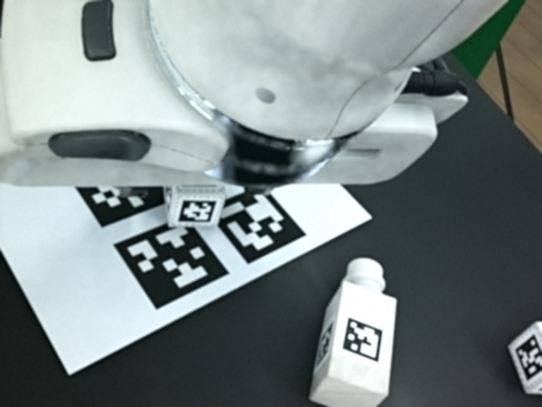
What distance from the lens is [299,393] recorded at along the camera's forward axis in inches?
10.94

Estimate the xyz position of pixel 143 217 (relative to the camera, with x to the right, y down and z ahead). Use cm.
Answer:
(-7.5, 0.8, 32.3)

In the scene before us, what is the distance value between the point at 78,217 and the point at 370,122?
200mm

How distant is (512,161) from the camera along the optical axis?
0.46m

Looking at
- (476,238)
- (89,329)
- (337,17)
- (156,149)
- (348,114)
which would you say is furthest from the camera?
(476,238)

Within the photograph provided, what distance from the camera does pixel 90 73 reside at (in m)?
0.17

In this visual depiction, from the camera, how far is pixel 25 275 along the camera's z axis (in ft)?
0.92

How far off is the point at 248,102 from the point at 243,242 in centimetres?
18.6

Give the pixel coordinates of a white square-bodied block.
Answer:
[351, 373]

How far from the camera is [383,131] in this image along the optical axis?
23.6 cm

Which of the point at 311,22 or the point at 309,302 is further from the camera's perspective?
the point at 309,302

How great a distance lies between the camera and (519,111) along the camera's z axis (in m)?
1.98

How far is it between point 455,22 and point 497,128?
16.10 inches

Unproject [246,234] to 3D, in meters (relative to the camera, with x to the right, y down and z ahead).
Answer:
(-0.015, 0.019, 0.334)

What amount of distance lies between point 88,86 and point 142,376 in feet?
0.50

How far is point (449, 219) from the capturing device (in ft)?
1.29

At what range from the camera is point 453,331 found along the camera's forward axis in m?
0.33
